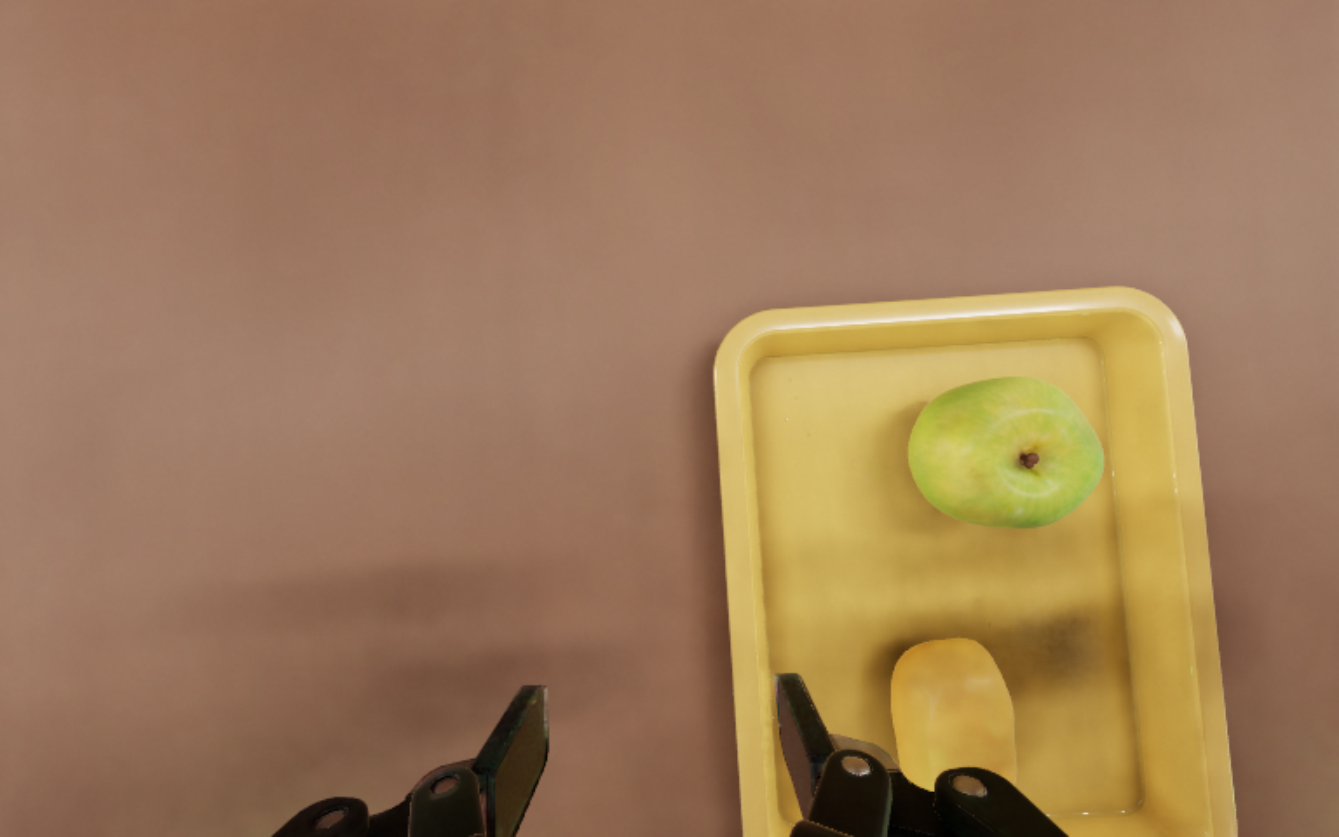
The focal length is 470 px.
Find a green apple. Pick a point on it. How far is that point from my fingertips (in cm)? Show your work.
Where the fingertips would meet: pixel (667, 705), depth ≈ 14.2 cm
Green apple: pixel (1038, 476), depth ≈ 23.0 cm
Ahead = object depth - fingertip depth = 23.0 - 14.2 = 8.8 cm
Right of the fingertips ≈ 18.0 cm
Down from the fingertips ≈ -5.8 cm
Straight-line distance = √(ahead² + right² + down²) = √(8.8² + 18.0² + (-5.8)²) = 20.9 cm
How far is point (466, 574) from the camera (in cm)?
30.4
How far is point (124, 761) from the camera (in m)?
0.30
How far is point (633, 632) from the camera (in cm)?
30.0
